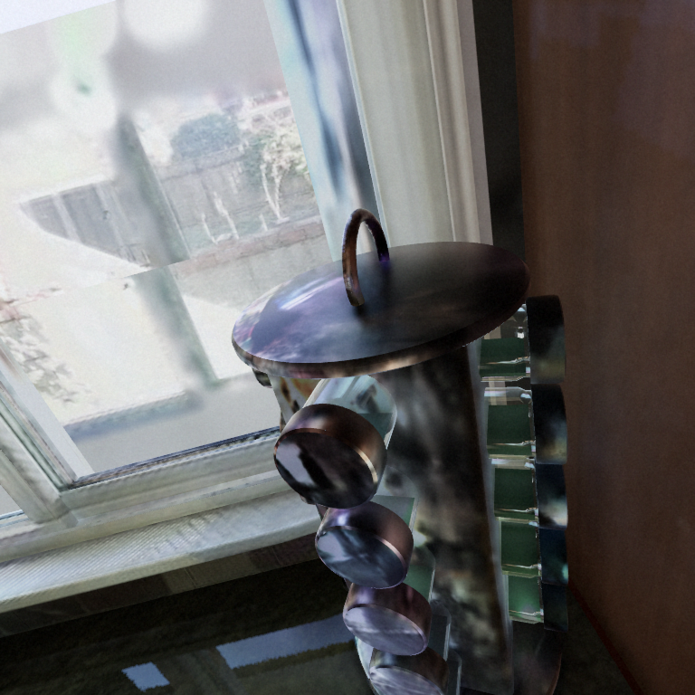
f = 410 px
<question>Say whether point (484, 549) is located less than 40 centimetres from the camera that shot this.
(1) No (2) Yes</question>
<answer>(2)</answer>
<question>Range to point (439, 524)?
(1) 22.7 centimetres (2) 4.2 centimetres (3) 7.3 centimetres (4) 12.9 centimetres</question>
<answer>(1)</answer>
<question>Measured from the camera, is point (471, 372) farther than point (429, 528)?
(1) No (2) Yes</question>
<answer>(1)</answer>
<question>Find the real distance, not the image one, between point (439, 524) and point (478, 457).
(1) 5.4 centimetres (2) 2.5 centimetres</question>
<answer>(1)</answer>
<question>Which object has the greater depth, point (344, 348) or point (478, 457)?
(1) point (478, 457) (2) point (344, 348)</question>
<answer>(1)</answer>
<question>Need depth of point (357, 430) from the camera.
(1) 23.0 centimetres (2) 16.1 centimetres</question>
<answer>(2)</answer>
